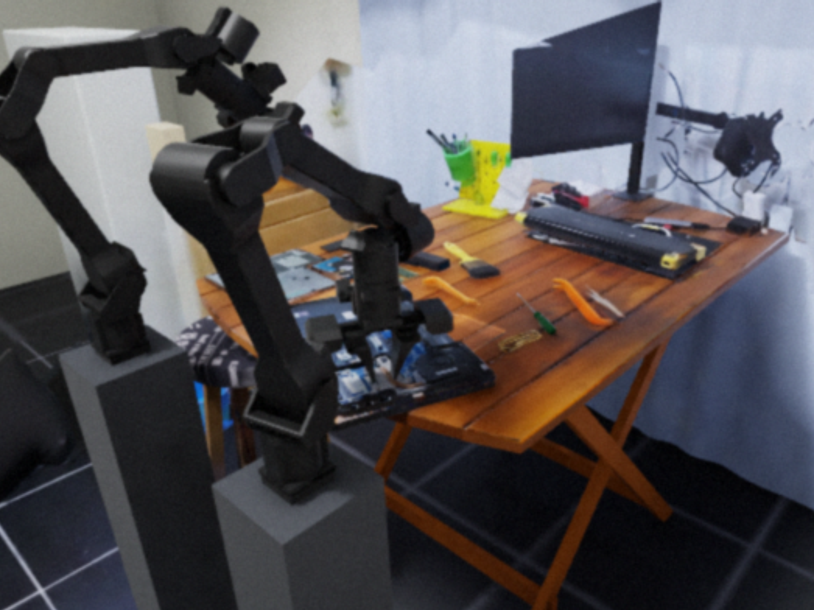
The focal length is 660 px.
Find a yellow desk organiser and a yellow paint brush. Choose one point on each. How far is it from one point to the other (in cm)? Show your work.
Yellow desk organiser: at (491, 157), depth ≈ 165.9 cm
Yellow paint brush: at (469, 263), depth ≈ 134.1 cm
Difference across the image ≈ 29.5 cm
Depth difference = 165.9 - 134.1 = 31.8 cm
Straight-line distance = √(difference across the image² + depth difference²) = √(29.5² + 31.8²) = 43.4 cm
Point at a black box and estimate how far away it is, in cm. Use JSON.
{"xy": [559, 226], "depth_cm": 144.0}
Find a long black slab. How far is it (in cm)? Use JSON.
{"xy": [610, 257], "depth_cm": 138.5}
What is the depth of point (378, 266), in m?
0.793
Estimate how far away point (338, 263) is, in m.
1.348
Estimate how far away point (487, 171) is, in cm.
170.1
